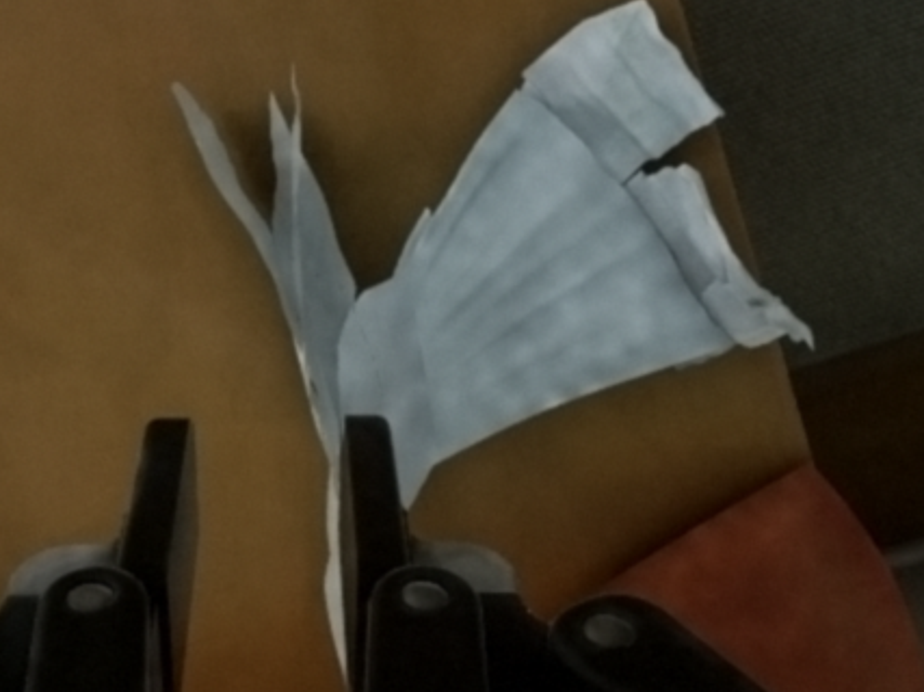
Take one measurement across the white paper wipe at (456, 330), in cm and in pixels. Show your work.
True span ~ 8.4 cm
Endpoints: (303, 375), (733, 251)
Apparent span = sqrt((733 - 303)**2 + (375 - 251)**2) = 448 px
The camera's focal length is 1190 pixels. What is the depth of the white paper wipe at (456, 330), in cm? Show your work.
Distance = focal length * true span / apparent span = 1190 * 8.4 / 448 = 22.3 cm
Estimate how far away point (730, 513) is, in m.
0.279
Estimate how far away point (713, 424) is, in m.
0.275
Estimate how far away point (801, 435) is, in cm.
27.5
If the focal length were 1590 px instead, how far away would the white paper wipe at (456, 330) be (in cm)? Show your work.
Distance = focal length * true span / apparent span = 1590 * 8.4 / 448 = 29.8 cm
